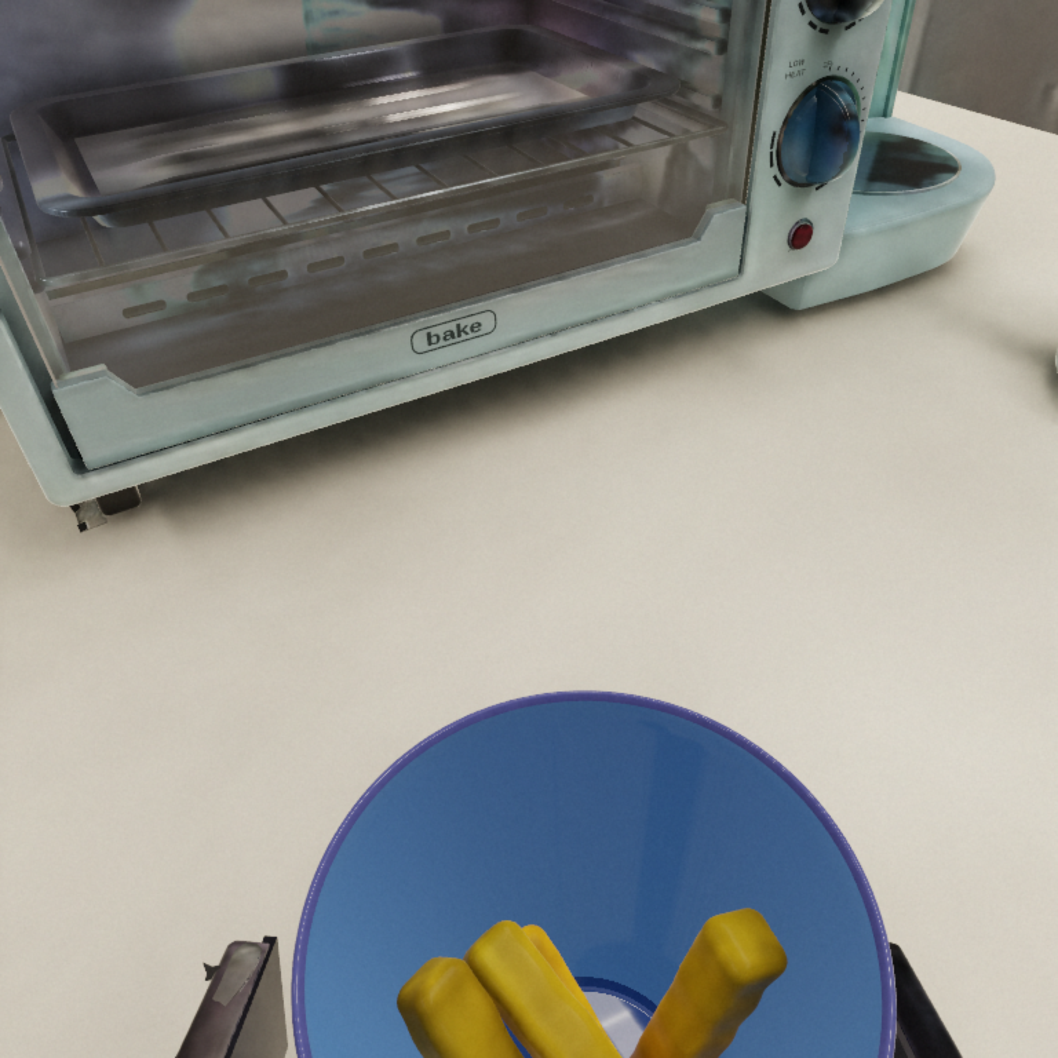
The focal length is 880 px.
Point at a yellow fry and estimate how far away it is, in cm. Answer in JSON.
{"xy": [449, 1011], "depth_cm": 14.3}
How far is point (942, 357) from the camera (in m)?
0.372
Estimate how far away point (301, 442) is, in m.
0.341
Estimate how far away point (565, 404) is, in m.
0.355
